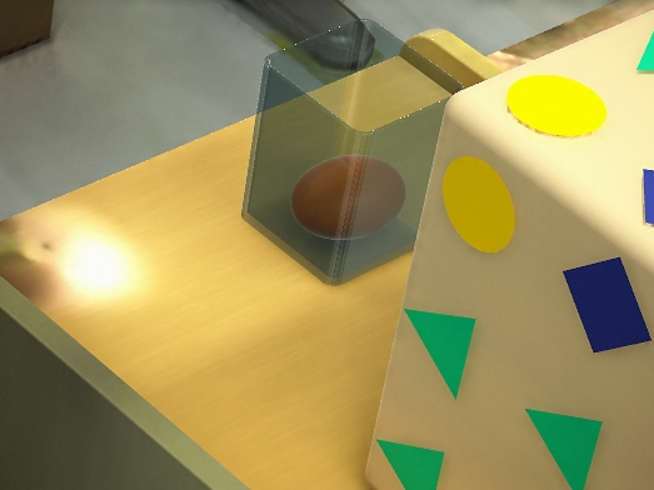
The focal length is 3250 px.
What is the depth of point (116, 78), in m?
3.115
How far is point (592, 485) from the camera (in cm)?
109.4
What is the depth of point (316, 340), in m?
1.255
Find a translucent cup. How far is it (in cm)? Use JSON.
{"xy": [348, 121], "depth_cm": 132.5}
